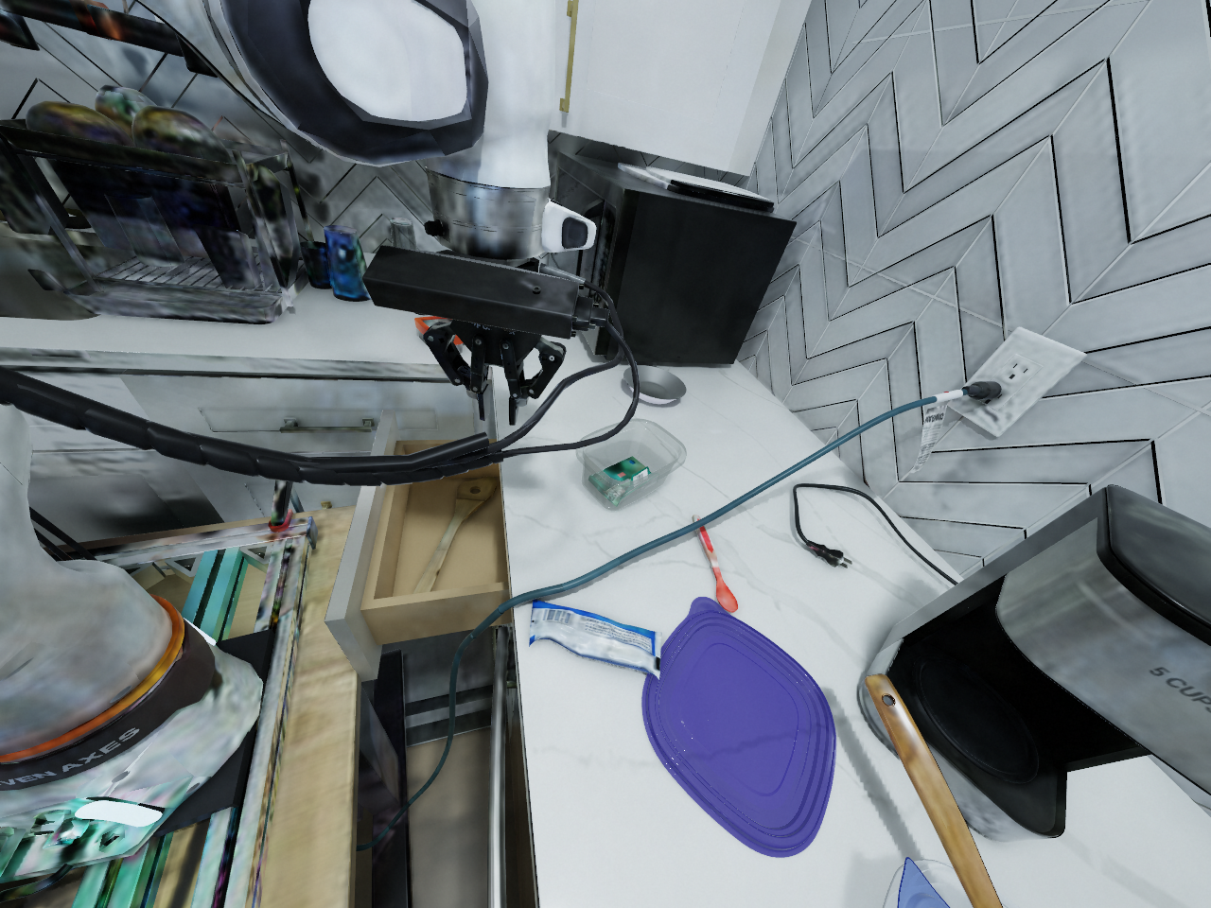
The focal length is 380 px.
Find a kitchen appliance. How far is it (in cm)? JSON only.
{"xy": [280, 273], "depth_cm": 69.9}
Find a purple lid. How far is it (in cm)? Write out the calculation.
Pixel: (720, 672)
Edges: (693, 800), (797, 661)
Apparent span = √((797 - 693)² + (800 - 661)²) = 174 px
True span ≈ 16.9 cm
Distance from the camera = focal length · true span / apparent span = 380 · 16.9 / 174 = 36.9 cm
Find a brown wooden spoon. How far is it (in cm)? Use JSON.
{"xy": [956, 846], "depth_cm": 26.1}
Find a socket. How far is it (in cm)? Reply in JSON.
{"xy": [1031, 379], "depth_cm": 47.0}
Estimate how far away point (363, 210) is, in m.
1.034
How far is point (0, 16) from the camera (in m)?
0.432
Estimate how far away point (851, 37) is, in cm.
68.2
